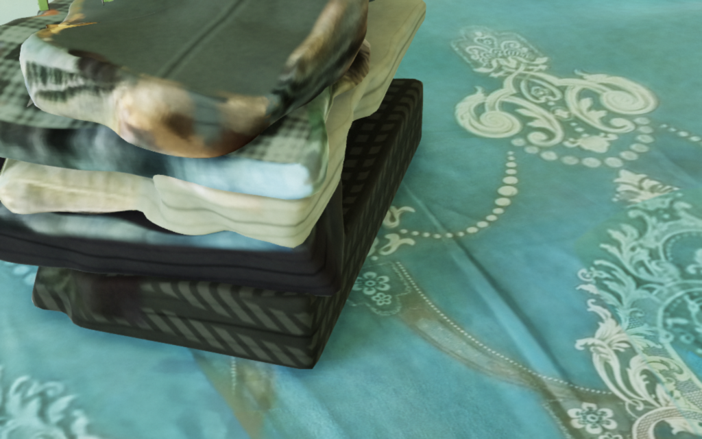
Q: Distance from camera to the spot at pixel (291, 182): does it exceed 20 inches?
A: yes
Q: At what distance from the camera does the spot at pixel (74, 111) appear?
A: roughly 30.6 inches
Q: How far away does the spot at pixel (352, 46) sit from the point where this was shot?
A: roughly 33.4 inches
Q: From this vantage point, how far off is the spot at pixel (63, 65)?
A: roughly 30.4 inches
